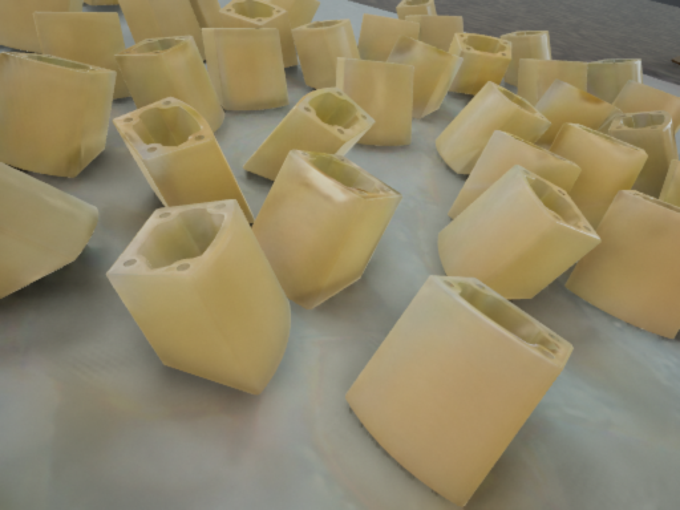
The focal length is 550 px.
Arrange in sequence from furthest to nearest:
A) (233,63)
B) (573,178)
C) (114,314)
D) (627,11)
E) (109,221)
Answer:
(627,11) → (233,63) → (573,178) → (109,221) → (114,314)

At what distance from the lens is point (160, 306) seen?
12.8cm

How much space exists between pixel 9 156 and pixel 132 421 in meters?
0.131

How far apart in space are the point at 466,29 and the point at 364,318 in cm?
43.8

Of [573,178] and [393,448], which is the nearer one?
[393,448]

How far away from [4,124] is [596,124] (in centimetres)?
26.3

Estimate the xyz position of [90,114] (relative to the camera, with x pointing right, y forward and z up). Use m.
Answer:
(-0.093, 0.206, 0.052)

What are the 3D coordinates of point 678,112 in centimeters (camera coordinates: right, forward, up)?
(18.2, 29.6, 7.7)

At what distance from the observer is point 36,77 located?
0.198 metres

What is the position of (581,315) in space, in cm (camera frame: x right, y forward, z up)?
(8.2, 18.6, -2.0)

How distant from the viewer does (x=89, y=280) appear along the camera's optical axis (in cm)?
16.2

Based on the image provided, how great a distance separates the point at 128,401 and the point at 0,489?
3.0cm

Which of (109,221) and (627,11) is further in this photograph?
(627,11)

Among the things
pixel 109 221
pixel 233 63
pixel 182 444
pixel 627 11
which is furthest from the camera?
pixel 627 11

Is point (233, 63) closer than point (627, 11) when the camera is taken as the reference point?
Yes

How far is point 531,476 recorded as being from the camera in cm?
13.2

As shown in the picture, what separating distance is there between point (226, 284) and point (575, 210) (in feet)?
0.404

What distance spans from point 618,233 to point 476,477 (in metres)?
0.110

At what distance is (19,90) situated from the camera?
0.200 m

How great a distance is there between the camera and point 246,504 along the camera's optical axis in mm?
115

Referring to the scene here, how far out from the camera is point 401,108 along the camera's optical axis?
27.2 cm

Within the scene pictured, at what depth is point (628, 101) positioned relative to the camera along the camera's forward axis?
1.017 feet

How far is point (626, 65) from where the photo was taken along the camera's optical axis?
343 mm
